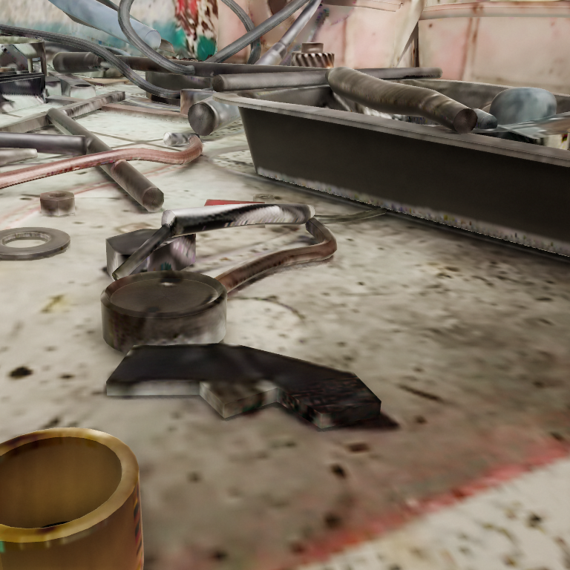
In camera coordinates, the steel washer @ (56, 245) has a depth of 23 centimetres.
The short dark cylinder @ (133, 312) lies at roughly 17 centimetres from the camera.
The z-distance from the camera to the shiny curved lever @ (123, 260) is 20 centimetres.
